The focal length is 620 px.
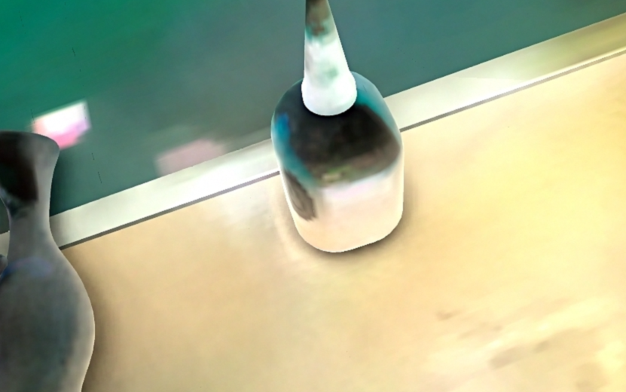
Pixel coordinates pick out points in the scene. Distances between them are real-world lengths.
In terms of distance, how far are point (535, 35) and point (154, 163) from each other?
240 mm

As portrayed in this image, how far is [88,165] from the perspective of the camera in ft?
1.174

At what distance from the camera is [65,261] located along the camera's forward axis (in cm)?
28.8

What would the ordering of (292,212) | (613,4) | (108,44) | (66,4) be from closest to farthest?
1. (292,212)
2. (613,4)
3. (108,44)
4. (66,4)

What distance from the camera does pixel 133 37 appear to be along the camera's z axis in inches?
16.51

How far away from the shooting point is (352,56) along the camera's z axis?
386mm

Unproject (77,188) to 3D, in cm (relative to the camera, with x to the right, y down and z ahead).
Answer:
(-13.3, -0.4, 34.9)

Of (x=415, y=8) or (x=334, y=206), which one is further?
(x=415, y=8)

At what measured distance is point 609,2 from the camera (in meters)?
0.389

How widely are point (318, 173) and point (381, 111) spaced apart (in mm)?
38

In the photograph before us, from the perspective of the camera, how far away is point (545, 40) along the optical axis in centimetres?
37.6

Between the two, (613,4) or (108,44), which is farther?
(108,44)

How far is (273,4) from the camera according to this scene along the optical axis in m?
0.423

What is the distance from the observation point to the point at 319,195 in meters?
0.263

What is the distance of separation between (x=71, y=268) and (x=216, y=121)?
0.125m

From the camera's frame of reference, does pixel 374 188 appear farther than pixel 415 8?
No

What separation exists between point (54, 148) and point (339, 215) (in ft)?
0.571

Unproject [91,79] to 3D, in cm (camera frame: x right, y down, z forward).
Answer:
(-14.3, -7.5, 40.0)

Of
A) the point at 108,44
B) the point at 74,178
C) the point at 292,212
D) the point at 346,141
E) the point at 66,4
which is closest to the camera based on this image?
the point at 346,141

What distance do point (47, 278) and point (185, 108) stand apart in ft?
0.469

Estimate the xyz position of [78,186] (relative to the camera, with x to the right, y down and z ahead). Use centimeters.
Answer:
(-13.2, -0.5, 35.0)

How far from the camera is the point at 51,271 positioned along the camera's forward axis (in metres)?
0.275

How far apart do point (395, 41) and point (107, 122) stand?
0.606ft
